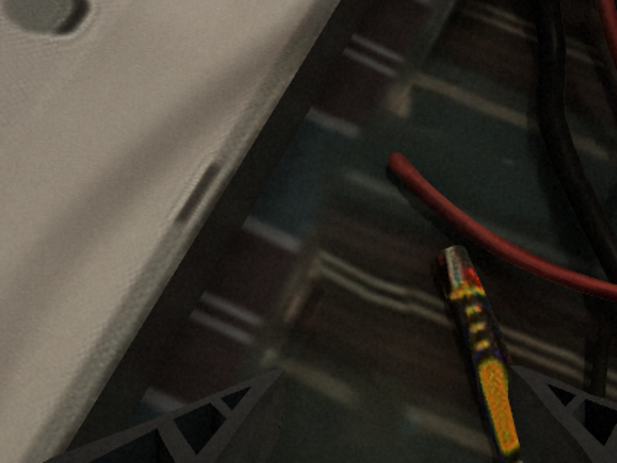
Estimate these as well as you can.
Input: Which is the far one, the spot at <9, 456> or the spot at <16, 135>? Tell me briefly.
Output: I think the spot at <16, 135>.
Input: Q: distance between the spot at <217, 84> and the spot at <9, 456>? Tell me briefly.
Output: Around 8.4 centimeters, point to point.
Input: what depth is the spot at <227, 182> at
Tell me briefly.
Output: About 18.3 centimeters.
